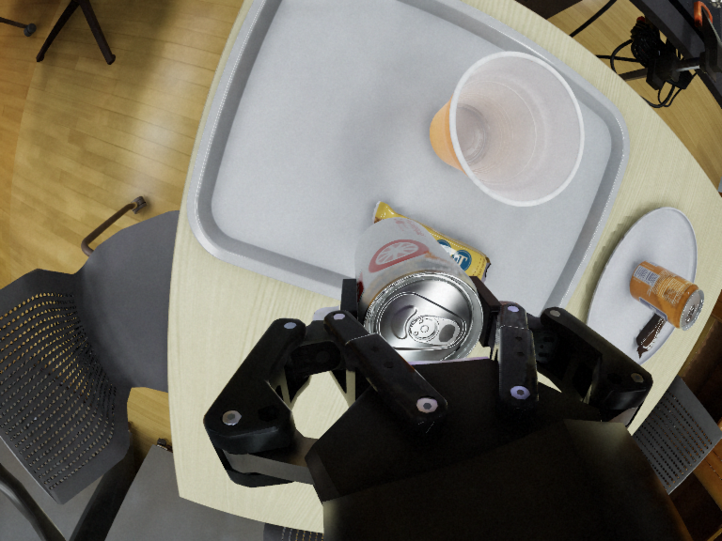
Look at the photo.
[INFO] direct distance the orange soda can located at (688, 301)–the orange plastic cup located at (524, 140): 27.7 centimeters
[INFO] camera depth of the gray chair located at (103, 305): 61.6 centimeters
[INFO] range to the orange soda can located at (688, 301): 22.6 centimeters
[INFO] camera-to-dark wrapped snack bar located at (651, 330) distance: 34.5 centimeters
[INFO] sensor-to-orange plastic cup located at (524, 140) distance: 21.2 centimeters
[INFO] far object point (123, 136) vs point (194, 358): point (123, 136)
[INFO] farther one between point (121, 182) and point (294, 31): point (121, 182)
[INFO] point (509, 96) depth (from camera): 19.7 centimeters
